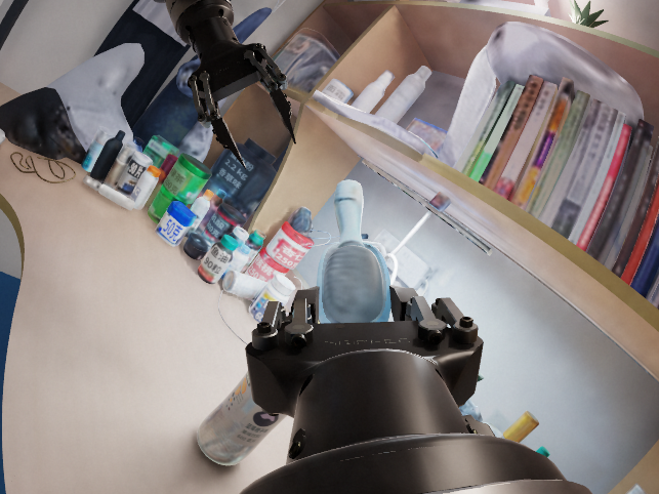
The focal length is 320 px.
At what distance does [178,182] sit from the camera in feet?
2.269

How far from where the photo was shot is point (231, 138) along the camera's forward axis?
0.297 metres

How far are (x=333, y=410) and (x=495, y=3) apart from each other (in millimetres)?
724

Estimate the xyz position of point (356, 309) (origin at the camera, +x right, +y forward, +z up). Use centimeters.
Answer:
(1.6, 19.8, -3.9)

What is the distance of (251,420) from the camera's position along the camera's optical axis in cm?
29.6

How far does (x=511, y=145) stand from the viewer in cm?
41.0

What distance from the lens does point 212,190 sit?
3.045ft

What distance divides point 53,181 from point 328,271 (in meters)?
0.653

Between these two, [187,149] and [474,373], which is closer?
[474,373]

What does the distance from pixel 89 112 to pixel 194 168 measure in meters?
0.352

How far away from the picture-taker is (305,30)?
875mm

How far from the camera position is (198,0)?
26.1cm

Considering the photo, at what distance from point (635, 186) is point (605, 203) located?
59 millimetres

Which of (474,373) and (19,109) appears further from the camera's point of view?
(19,109)

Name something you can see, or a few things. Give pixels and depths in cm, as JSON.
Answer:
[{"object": "book", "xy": [602, 175], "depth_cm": 32.5}, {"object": "light blue hairbrush", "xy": [364, 286], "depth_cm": 20.9}]

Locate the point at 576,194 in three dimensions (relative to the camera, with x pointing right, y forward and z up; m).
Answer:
(0.337, 0.346, 0.069)

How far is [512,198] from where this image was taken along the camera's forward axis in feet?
1.289

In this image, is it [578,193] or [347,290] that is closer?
[347,290]
